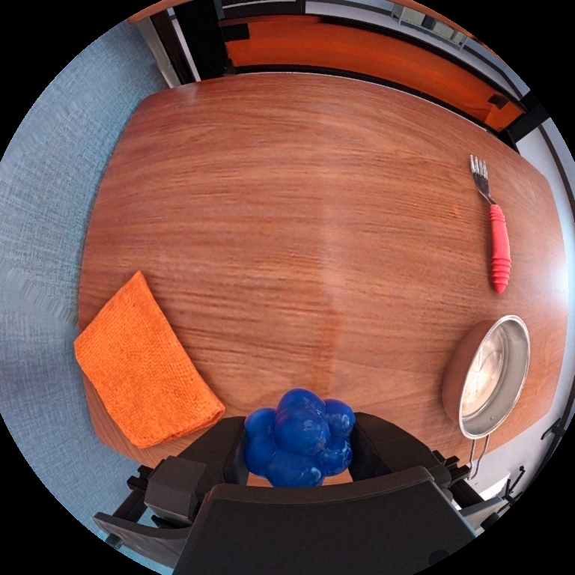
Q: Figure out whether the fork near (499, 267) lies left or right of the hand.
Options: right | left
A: right
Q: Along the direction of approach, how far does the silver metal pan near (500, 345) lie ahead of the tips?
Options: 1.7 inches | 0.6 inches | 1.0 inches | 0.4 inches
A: 1.7 inches
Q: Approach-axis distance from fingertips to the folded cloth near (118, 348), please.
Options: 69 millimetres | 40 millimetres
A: 40 millimetres
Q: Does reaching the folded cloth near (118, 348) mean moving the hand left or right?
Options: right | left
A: left
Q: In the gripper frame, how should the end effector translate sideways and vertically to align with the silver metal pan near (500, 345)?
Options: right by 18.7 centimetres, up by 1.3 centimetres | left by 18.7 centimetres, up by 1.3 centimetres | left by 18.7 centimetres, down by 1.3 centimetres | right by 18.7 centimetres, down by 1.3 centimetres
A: right by 18.7 centimetres, up by 1.3 centimetres
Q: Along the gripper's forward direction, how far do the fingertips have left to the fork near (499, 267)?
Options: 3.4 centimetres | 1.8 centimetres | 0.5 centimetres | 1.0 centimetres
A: 3.4 centimetres
